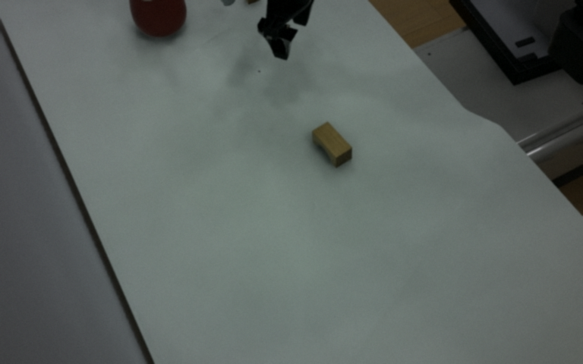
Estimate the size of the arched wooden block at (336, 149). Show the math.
Actual span ≈ 6.4 cm
Edge pixels: (317, 128), (347, 161)
Span in the image = √((347 - 317)² + (161 - 128)²) = 45 px
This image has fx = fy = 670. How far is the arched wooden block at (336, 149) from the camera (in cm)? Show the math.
Depth = focal length · actual span / span in the image = 670 · 6.4 / 45 = 95.3 cm
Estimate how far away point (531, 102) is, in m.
1.47
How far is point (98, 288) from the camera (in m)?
0.71
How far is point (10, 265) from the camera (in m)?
0.34
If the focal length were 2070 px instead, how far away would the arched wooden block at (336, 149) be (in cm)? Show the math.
Depth = focal length · actual span / span in the image = 2070 · 6.4 / 45 = 294.4 cm
